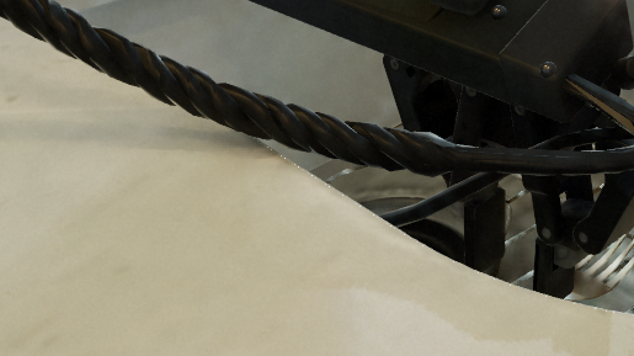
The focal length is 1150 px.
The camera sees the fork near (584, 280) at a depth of 56.3 cm.
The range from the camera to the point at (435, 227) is 68.1 cm.
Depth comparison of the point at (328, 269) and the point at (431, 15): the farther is the point at (431, 15).
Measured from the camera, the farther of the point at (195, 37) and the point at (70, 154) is the point at (195, 37).
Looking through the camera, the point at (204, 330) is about 23.2 cm away.
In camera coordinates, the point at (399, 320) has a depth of 22.9 cm.
